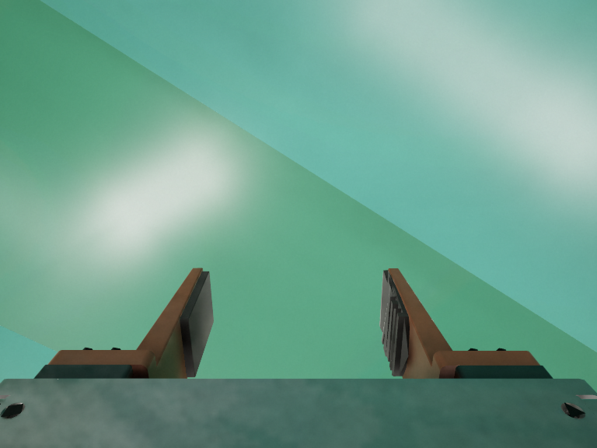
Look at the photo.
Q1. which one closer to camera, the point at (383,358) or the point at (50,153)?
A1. the point at (50,153)

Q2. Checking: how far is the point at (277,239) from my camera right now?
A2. 35.5 cm

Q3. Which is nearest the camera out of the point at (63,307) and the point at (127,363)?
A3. the point at (127,363)

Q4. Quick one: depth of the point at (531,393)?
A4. 9.6 cm

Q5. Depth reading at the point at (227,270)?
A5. 38.5 cm

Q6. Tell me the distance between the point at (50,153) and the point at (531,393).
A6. 36.8 cm

